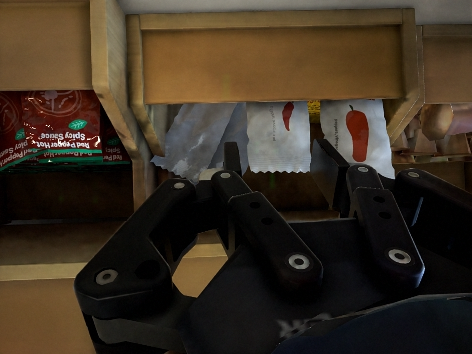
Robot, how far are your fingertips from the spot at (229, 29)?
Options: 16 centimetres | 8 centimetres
8 centimetres
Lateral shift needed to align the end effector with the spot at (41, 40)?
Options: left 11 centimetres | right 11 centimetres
left 11 centimetres
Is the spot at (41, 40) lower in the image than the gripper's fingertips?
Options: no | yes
no
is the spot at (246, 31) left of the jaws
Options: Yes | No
Yes
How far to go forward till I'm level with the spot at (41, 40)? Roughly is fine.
1 centimetre
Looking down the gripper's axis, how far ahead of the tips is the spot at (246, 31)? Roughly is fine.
4 centimetres
